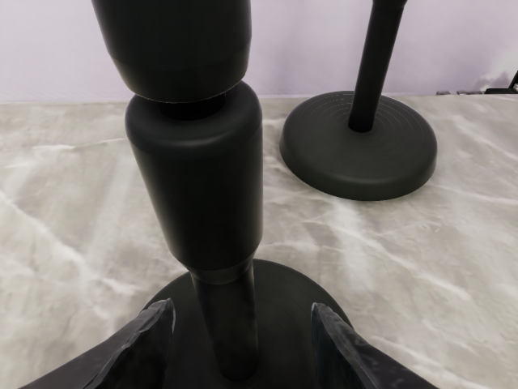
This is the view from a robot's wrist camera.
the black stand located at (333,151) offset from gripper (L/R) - 5.9 cm to the right.
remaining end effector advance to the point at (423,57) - 29.3 cm.
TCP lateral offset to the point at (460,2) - 19.4 cm to the right.
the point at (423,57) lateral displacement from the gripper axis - 17.9 cm to the right.
